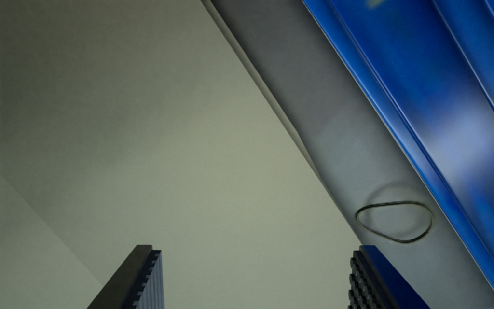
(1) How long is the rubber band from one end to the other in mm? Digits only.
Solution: 44
